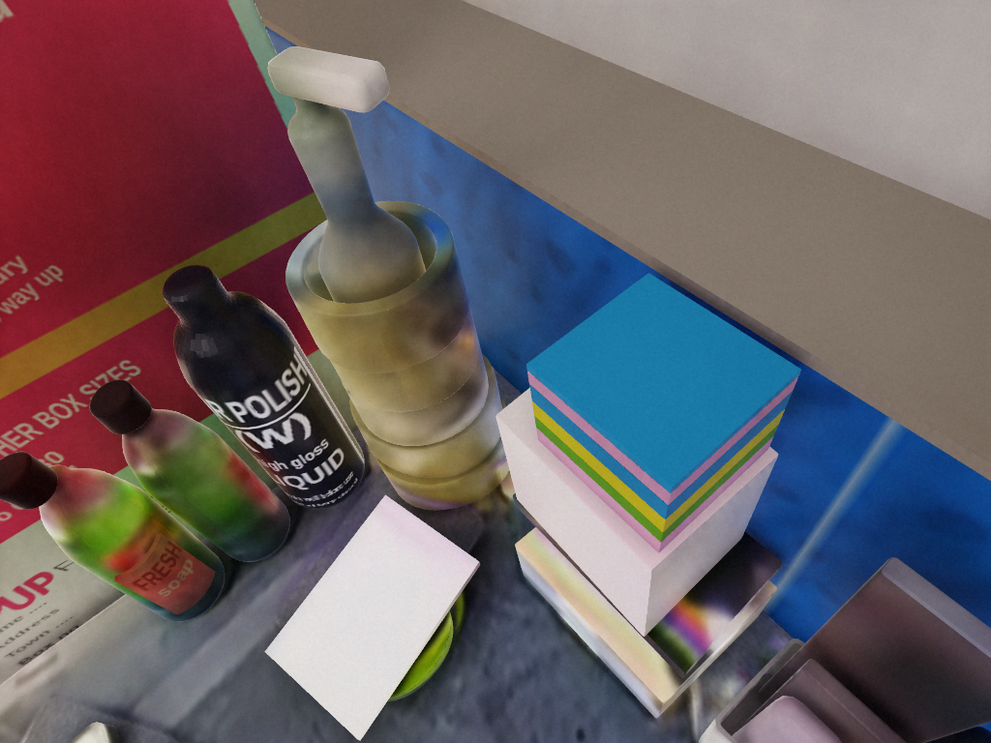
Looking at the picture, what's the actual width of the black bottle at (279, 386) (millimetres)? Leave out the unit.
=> 70
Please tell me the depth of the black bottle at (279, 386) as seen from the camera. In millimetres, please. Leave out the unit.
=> 415
